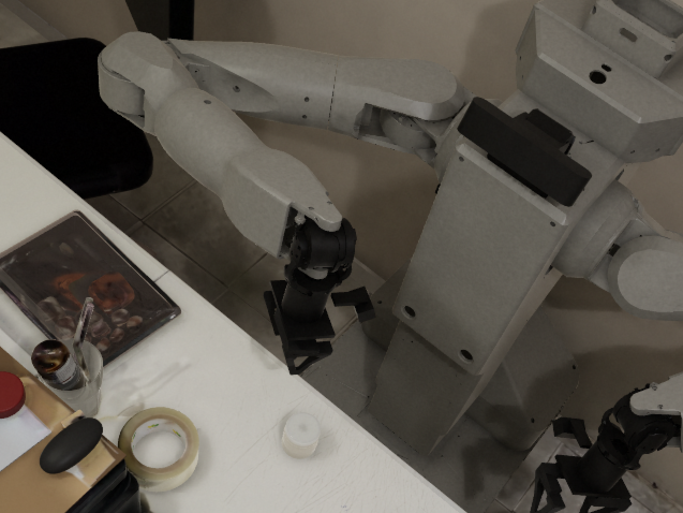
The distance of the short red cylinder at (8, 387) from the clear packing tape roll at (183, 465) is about 0.26m.
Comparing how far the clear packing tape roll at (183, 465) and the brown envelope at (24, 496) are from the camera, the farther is the clear packing tape roll.
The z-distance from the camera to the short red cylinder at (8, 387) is 1.13m.
